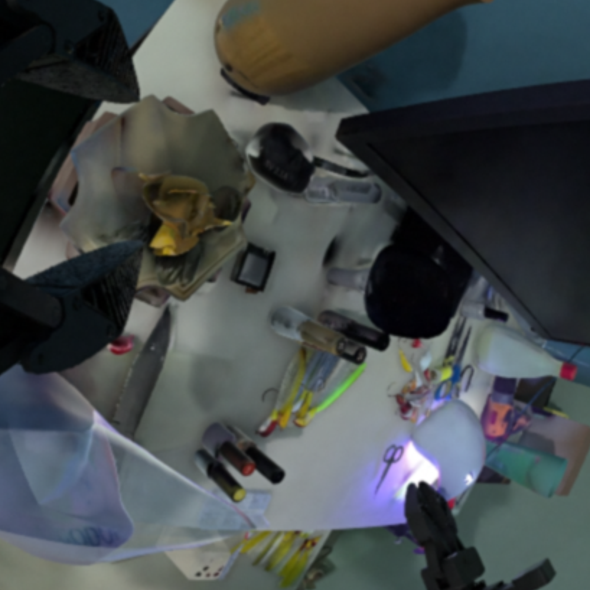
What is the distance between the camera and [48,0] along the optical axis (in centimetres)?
8.8

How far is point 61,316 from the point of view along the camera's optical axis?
116mm

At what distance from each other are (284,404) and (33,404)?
0.942 ft

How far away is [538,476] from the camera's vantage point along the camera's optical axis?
0.723 metres

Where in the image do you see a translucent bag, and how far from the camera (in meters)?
[22, 485], 0.150 meters

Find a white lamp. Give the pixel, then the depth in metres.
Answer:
(456, 421), 0.657 metres

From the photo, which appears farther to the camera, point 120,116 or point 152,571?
point 152,571

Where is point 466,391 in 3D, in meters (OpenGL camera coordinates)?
(0.306, -0.177, -0.735)

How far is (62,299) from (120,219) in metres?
0.145

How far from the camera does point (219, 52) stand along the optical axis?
12.42 inches

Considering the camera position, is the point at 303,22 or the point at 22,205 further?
the point at 22,205

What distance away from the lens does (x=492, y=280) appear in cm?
51.4

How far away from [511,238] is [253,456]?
0.320 metres

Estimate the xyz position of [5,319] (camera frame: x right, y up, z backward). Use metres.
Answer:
(-0.079, -0.008, -0.101)

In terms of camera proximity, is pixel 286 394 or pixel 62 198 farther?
pixel 286 394

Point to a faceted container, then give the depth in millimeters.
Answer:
[188,183], 241 millimeters

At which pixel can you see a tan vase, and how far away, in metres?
(296, 38), 0.261 metres

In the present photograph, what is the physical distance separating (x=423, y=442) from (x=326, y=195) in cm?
43.6

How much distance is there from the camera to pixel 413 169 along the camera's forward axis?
33.4cm

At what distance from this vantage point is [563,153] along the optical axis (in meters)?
0.232

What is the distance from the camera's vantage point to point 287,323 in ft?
1.359
